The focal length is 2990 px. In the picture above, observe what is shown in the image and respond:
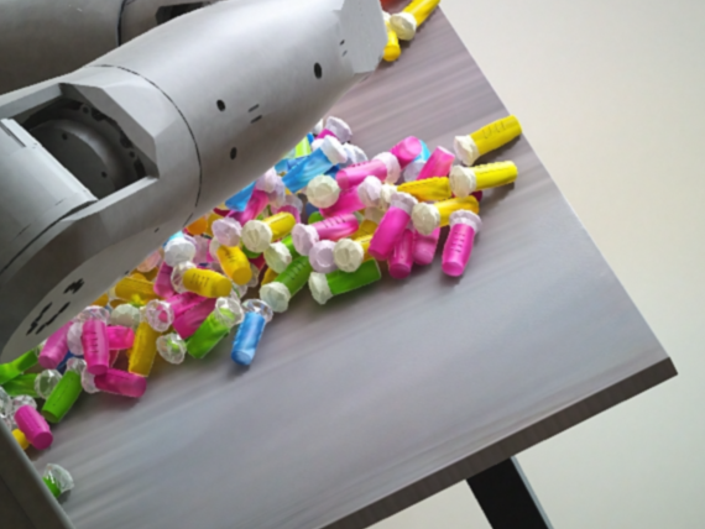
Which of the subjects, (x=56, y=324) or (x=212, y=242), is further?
(x=212, y=242)

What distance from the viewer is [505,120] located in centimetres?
241.0

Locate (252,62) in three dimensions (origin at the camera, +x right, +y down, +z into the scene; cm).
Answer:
(-6.0, -12.3, 181.6)

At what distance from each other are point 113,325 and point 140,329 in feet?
0.109

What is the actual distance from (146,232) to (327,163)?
69.9 centimetres

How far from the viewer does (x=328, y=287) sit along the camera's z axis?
2336 millimetres

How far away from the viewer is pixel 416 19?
2605 mm

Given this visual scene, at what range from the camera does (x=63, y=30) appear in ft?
6.762

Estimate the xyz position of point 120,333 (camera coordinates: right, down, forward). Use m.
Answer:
(-0.184, 0.055, 2.379)

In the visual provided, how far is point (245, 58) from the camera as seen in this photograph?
1.813 m

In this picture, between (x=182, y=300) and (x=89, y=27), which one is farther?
(x=182, y=300)

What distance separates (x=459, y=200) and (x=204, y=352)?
9.20 inches

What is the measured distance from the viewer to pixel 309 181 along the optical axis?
2.378m

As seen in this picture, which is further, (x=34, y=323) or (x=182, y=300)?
(x=182, y=300)

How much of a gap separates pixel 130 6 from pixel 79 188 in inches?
16.50

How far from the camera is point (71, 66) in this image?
2.059 m

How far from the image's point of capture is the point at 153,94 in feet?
5.715
